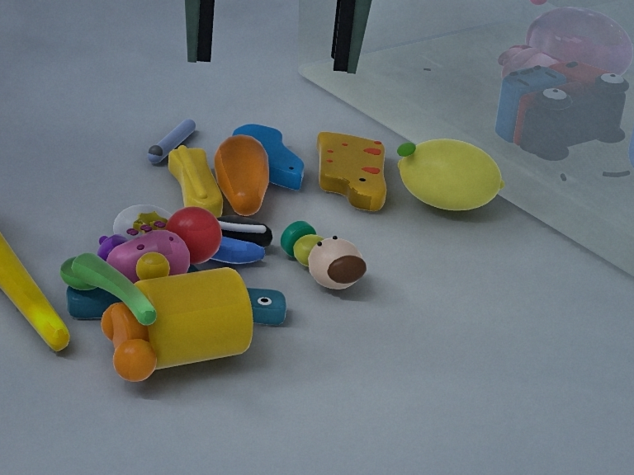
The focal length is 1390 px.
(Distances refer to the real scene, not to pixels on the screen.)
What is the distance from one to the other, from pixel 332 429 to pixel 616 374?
0.155 metres

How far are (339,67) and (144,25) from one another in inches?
12.06

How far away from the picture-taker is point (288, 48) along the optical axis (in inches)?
39.42

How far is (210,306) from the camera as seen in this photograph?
24.96 inches

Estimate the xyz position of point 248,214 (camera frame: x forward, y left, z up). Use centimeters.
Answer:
(76.8, 3.8, 1.3)

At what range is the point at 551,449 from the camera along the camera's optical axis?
628mm

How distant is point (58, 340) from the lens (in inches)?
25.39

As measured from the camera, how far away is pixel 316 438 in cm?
61.7

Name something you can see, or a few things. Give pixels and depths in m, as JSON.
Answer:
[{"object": "pale yellow round toy", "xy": [461, 187], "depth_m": 0.788}, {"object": "green toy spoon", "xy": [105, 278], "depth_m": 0.647}, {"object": "orange toy carrot", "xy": [232, 159], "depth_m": 0.782}, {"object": "short yellow bar", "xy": [186, 164], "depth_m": 0.794}, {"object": "yellow cup toy", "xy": [188, 317], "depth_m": 0.629}]

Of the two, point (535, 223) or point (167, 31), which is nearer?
point (535, 223)

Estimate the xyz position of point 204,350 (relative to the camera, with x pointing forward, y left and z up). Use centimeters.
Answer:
(63.8, 5.2, -5.2)

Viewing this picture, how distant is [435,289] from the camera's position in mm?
737

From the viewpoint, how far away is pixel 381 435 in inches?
24.58

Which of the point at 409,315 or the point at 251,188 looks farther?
the point at 251,188

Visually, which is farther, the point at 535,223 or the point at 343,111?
the point at 343,111

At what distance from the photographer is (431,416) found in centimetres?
64.0

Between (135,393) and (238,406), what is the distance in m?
0.047
